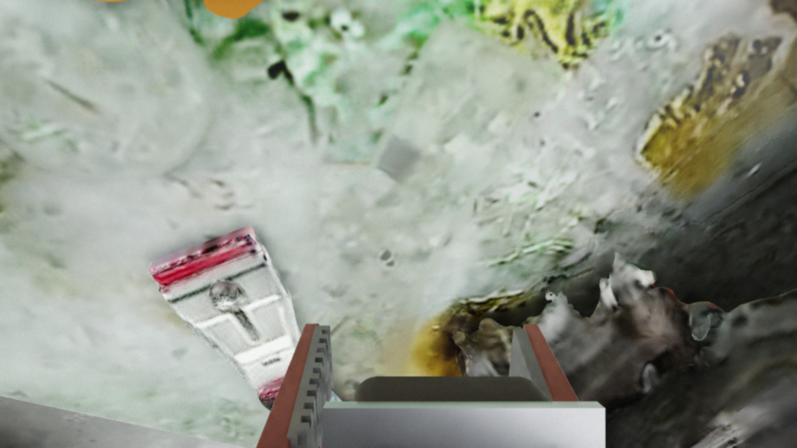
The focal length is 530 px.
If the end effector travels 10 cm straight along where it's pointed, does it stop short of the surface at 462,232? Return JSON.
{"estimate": false}
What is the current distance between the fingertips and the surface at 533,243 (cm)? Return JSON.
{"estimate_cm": 9.0}
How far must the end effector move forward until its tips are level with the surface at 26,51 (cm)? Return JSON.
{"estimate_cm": 2.2}
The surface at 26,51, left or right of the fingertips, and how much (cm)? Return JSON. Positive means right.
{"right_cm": -10.4}
